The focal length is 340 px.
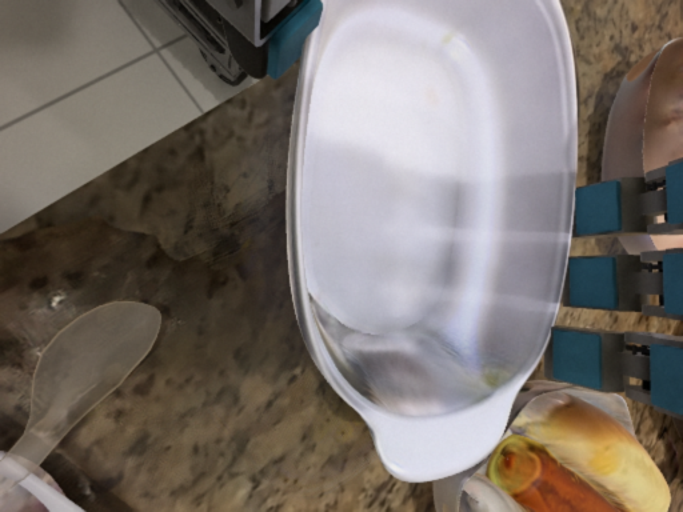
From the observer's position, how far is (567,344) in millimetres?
152

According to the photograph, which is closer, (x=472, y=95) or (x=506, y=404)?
(x=506, y=404)

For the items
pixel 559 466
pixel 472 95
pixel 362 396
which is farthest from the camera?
pixel 472 95

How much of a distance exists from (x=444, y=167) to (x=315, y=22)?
0.381 feet

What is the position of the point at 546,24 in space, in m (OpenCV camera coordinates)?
(0.097, -0.109, 0.162)

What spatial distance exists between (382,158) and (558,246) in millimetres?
96

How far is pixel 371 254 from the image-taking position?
0.177m

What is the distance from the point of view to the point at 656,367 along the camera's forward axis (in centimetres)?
12.3

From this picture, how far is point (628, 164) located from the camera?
0.223 meters

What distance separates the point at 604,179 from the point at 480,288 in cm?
14.4

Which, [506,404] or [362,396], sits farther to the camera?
[506,404]

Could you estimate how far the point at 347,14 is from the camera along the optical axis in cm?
15.0

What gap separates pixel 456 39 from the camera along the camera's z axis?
18.5 cm

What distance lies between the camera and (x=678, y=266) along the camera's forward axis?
0.122m

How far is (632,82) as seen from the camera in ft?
0.760

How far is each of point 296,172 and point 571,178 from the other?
138 millimetres

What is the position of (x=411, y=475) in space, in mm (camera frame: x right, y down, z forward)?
(26, 82, 128)
